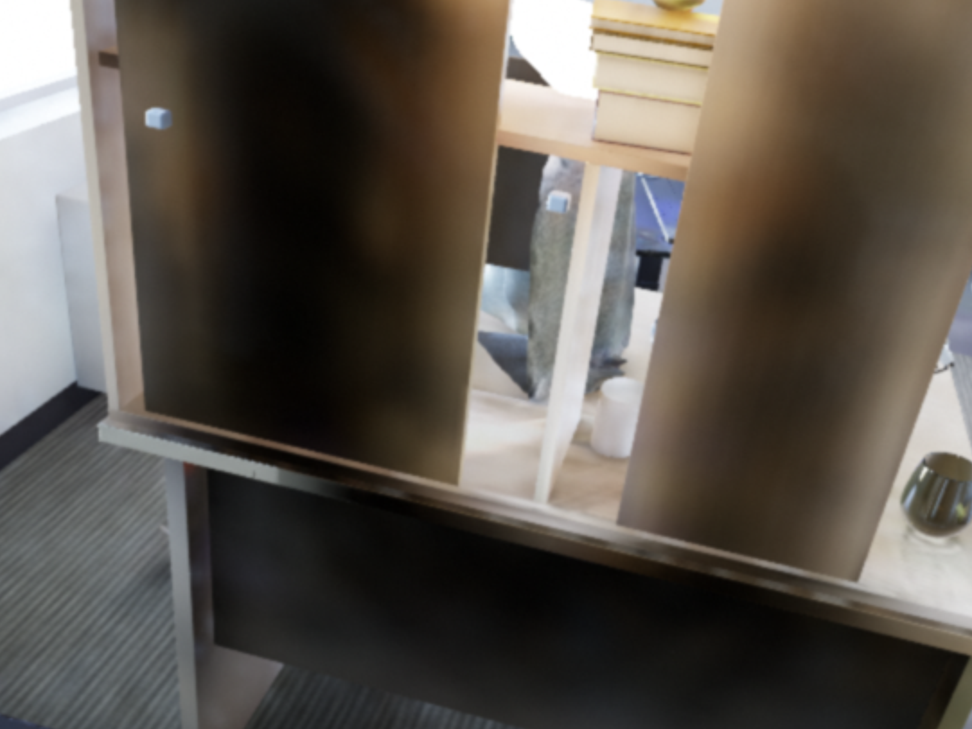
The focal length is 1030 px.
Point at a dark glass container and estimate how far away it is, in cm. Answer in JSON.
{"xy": [936, 487], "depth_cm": 133.0}
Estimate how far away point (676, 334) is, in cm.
117.1
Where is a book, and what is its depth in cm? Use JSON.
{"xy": [662, 20], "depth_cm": 109.0}
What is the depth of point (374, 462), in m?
1.35
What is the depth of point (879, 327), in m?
1.12
